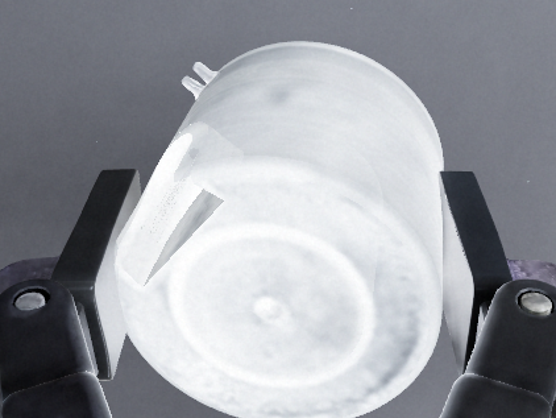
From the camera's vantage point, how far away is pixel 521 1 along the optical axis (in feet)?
0.777

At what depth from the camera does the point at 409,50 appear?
0.811 ft

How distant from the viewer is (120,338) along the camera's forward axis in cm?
13.9

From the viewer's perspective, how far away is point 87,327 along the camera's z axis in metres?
0.127

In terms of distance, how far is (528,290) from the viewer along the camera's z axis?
119mm

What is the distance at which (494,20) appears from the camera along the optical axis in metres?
0.240
